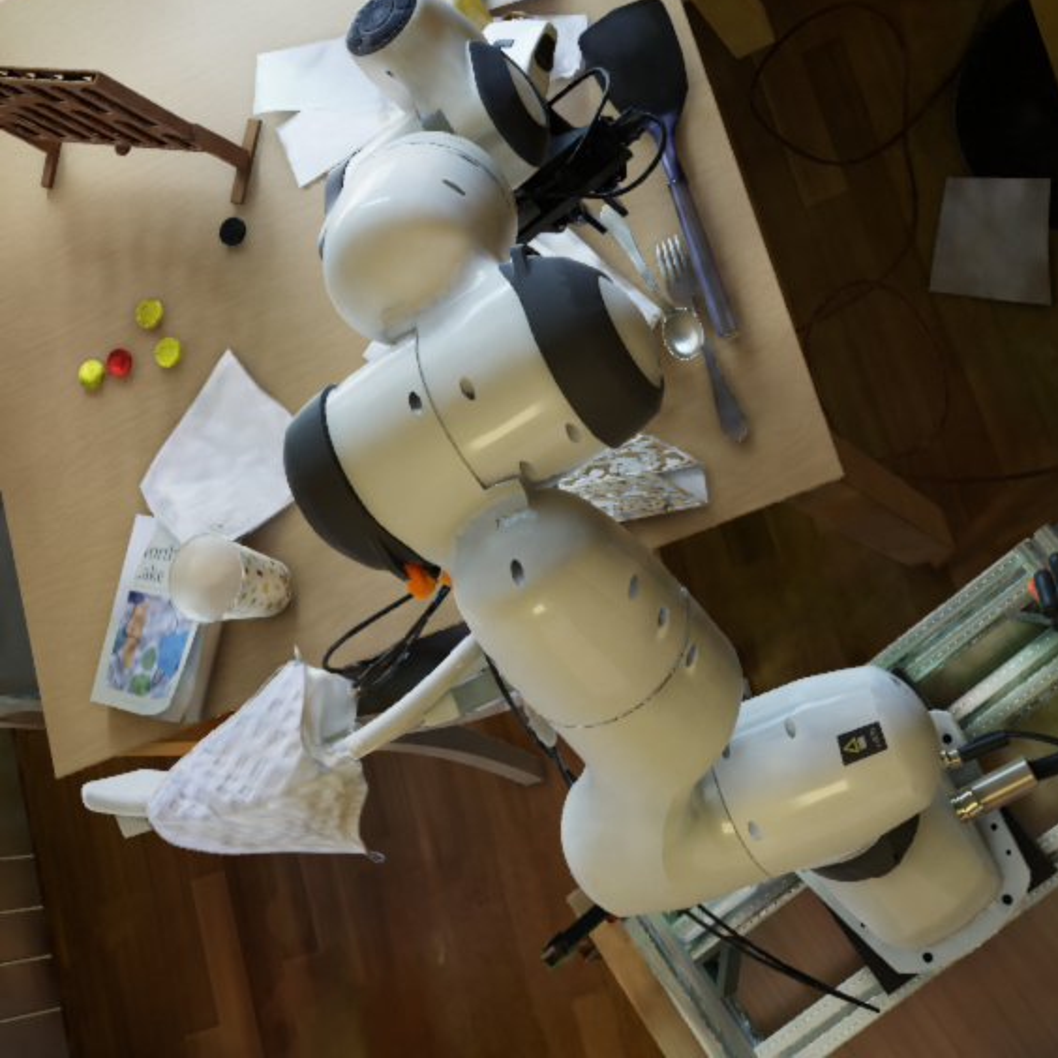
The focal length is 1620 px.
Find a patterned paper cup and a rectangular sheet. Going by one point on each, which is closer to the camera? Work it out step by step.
Patterned paper cup: at (222, 574), depth ≈ 163.1 cm
Rectangular sheet: at (970, 250), depth ≈ 217.2 cm
Depths: 163.1 < 217.2
Closer to the camera: patterned paper cup
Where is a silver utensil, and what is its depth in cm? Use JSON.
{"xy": [736, 432], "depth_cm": 148.2}
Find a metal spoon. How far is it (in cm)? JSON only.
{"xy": [685, 323], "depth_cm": 142.4}
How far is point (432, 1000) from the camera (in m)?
2.311
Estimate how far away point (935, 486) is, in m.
2.155
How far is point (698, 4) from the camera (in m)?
2.193
